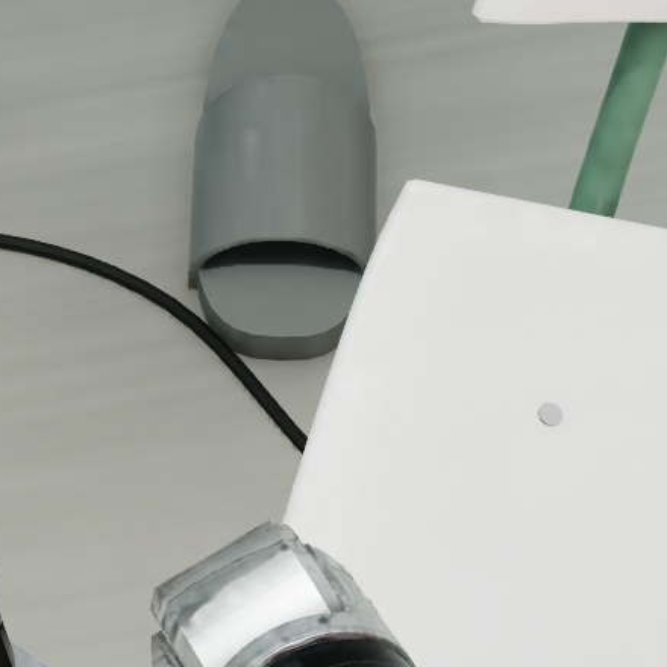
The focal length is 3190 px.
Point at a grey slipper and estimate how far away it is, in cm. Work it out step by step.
Position in the image: (267, 296)
Edge pixels: (194, 166), (377, 175)
Size in the image = √((377 - 194)² + (175 - 166)²) = 183 px
Actual size ≈ 10.4 cm
Depth = focal length · actual size / size in the image = 3190 · 10.4 / 183 = 181.3 cm
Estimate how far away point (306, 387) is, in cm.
176.5
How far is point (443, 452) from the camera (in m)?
1.21
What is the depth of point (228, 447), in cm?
174.1
